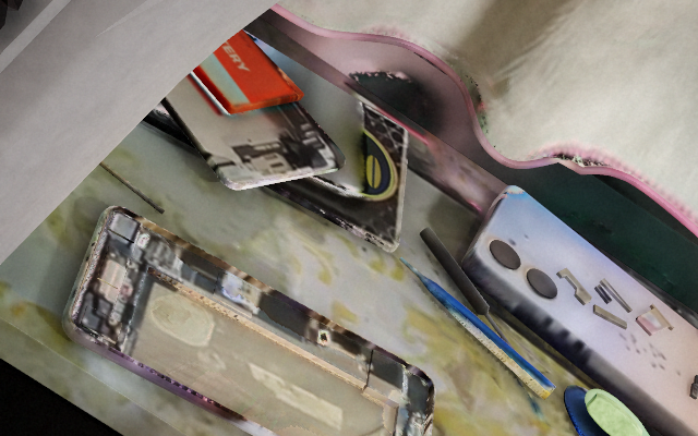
> How far from the phone component @ x=277, y=153 is the disassembled smartphone @ x=255, y=371 in m? Answer in JSON.
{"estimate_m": 0.127}
> Less than 2 m between the lens and the phone component @ x=277, y=153? Answer in JSON.
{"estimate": true}
> For this image, determine the depth of pixel x=94, y=31. Answer in m. Answer in JSON.
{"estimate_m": 0.305}
> is the disassembled smartphone @ x=255, y=371 more distant from the lens than the black screwdriver @ x=445, y=263
Answer in JSON.
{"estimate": false}
> What's the depth to the green toothbrush @ x=601, y=408 in m? Answer in JSON.
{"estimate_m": 0.761}
> camera to pixel x=4, y=124 distance pls
Answer in m. Answer in JSON.
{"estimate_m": 0.306}
> Camera distance of pixel x=283, y=71 in m? Answer in JSON.
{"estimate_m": 0.818}
